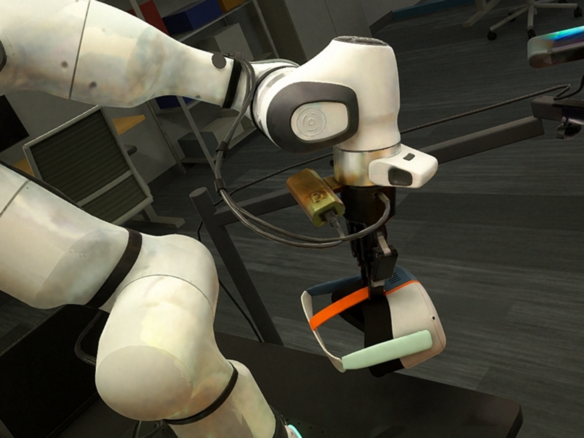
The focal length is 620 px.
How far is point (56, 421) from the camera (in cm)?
124.4
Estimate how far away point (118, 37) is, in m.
0.64
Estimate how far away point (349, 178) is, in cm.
79.5
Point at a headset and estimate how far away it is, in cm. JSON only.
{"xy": [409, 324], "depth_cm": 84.2}
